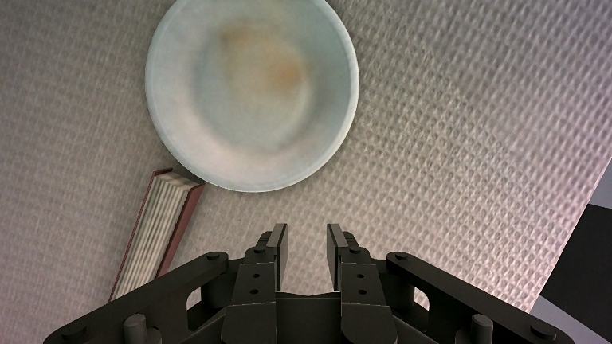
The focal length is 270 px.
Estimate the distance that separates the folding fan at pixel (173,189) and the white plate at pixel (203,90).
8.8 cm
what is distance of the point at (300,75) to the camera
23.0 cm
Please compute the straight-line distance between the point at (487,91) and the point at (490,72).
1.6 cm
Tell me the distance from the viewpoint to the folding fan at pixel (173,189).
21.6 cm
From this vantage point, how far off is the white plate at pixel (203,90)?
23.2 cm
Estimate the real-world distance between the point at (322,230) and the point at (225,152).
11.3 cm
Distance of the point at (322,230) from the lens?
25.1 cm
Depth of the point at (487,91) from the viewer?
23.4 cm
